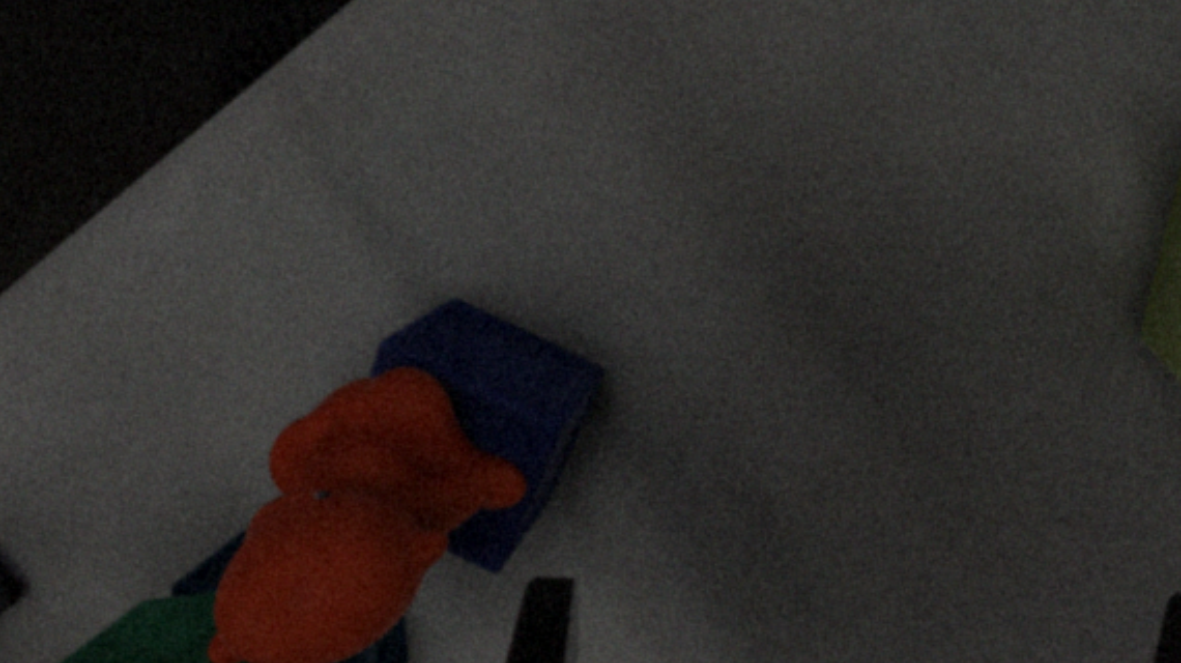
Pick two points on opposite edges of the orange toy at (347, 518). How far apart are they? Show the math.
Actual size ≈ 8.4 cm
Edges: (209, 657), (453, 413)
Apparent size = √((453 - 209)² + (657 - 413)²) = 345 px
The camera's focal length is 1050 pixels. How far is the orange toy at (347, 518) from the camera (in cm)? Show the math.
Depth = focal length · actual size / apparent size = 1050 · 8.4 / 345 = 25.6 cm
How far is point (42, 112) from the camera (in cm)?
100.7
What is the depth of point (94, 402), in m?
0.38
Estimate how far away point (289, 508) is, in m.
0.24
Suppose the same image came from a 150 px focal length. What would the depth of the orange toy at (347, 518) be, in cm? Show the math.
Depth = focal length · actual size / apparent size = 150 · 8.4 / 345 = 3.7 cm
